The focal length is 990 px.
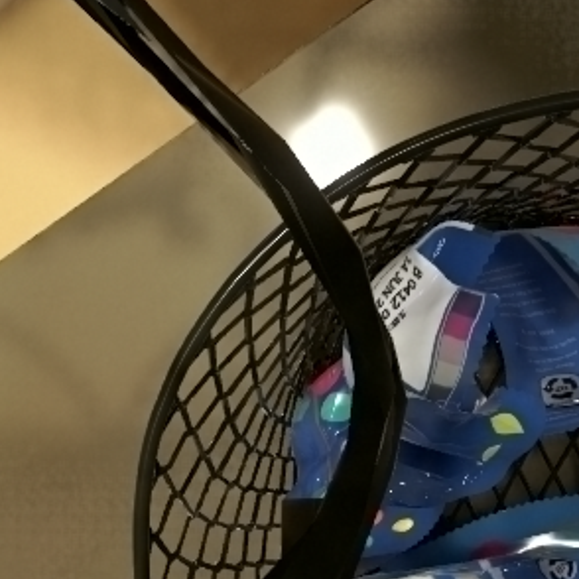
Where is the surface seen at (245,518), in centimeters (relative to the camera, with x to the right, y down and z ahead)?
(-1.4, 7.1, 30.3)

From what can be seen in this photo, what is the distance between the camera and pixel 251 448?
0.23 metres

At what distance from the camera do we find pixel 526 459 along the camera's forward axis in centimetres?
28.4

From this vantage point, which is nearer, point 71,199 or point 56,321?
point 56,321

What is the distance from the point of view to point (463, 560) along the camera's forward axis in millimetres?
275

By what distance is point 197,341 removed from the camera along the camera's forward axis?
0.586ft

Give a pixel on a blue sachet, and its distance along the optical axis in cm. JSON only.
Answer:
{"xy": [558, 572], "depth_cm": 24.8}

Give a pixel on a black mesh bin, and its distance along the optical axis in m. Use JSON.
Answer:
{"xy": [540, 105], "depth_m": 0.163}

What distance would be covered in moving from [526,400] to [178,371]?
7.4cm

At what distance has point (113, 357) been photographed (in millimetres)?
302

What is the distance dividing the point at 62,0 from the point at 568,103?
1.134 feet

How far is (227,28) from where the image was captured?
446mm

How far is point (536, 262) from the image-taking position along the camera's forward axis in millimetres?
254

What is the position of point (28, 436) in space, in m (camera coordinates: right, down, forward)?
(-0.084, 0.047, 0.312)

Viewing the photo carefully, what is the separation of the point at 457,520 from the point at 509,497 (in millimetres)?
16

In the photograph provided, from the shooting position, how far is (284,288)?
0.643 feet

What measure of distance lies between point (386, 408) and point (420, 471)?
15.7 centimetres
